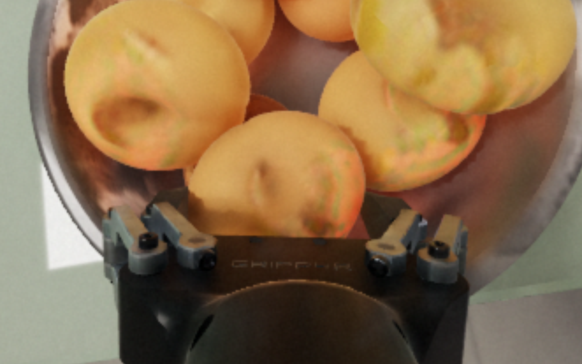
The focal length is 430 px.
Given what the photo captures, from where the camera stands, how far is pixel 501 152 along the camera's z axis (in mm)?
225

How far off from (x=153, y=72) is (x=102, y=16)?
0.122 ft

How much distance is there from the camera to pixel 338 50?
0.274 metres

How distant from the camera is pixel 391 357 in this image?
7.6 centimetres

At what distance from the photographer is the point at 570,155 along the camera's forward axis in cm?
18.7

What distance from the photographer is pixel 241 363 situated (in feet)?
0.231

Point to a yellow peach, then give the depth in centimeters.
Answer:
(164, 83), 17.3 centimeters

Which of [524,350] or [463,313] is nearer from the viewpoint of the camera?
[463,313]

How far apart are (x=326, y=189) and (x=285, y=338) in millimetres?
113

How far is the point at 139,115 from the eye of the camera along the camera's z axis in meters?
0.189

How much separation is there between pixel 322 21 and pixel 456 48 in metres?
0.090

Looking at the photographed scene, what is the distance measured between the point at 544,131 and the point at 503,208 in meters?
0.040

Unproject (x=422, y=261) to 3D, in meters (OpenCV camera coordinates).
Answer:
(0.034, 0.019, 0.119)

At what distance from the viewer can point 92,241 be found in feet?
0.632

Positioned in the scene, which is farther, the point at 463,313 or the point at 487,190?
the point at 487,190

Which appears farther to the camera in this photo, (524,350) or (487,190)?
(524,350)

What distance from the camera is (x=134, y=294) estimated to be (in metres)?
0.107

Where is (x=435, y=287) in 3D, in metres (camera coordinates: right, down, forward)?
(0.036, 0.026, 0.117)
